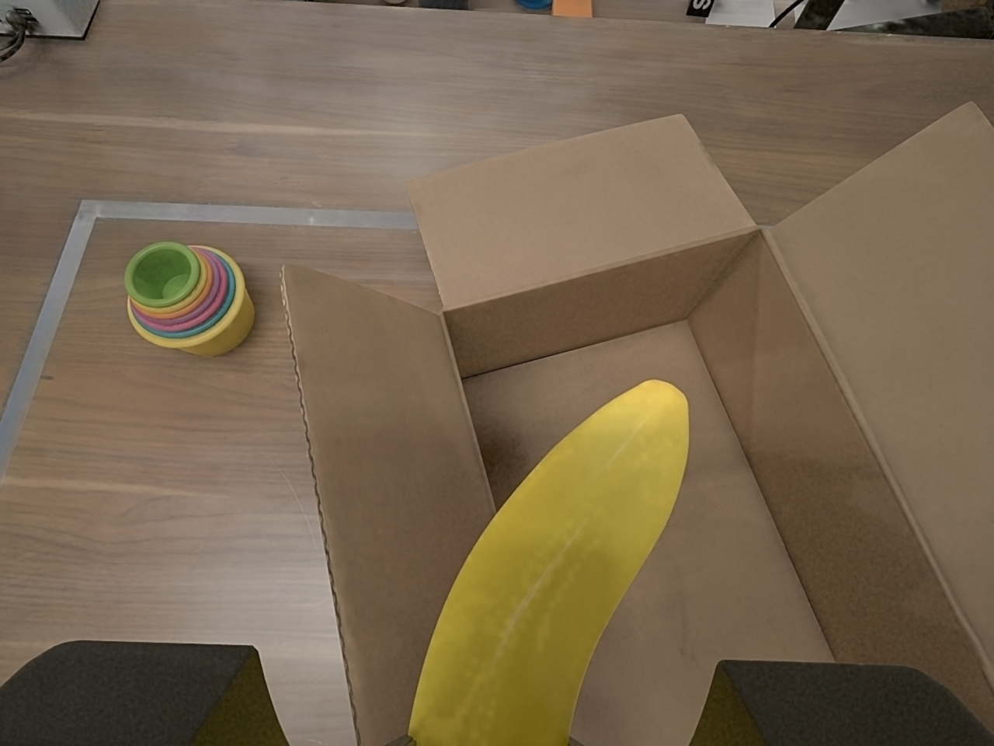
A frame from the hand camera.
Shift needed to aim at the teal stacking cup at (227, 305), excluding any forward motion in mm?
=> left by 202 and up by 73
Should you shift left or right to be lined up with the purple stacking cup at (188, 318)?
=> left
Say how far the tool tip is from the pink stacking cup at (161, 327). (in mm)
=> 364
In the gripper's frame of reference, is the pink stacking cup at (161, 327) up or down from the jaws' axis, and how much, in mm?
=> up by 60
